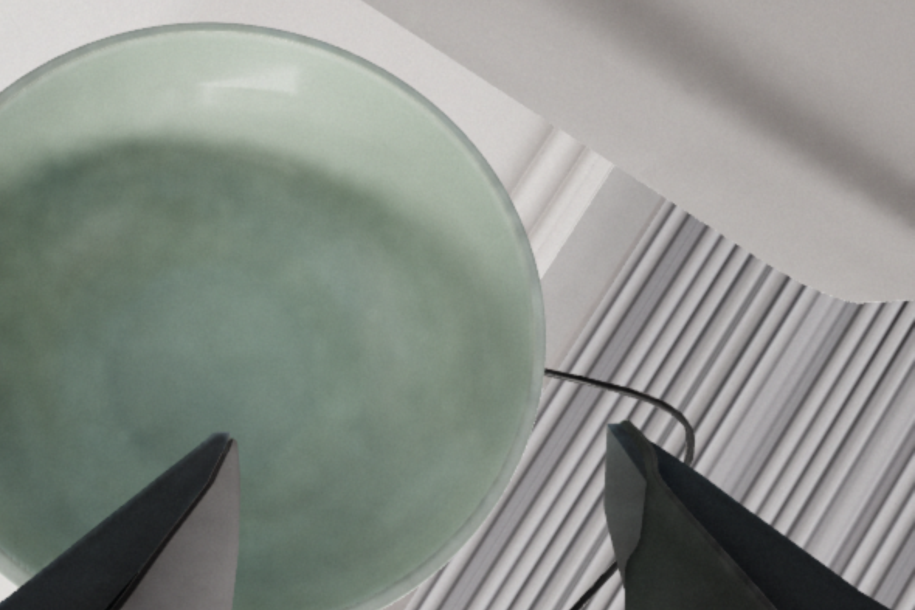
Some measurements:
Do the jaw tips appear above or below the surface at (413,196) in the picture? below
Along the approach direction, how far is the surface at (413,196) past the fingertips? 15.7 cm
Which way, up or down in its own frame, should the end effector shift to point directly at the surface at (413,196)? down
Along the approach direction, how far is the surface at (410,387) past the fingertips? 13.8 cm
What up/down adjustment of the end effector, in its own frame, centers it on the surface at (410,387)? down by 6.6 cm
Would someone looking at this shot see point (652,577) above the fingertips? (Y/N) N
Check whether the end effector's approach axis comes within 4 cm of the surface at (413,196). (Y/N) Y
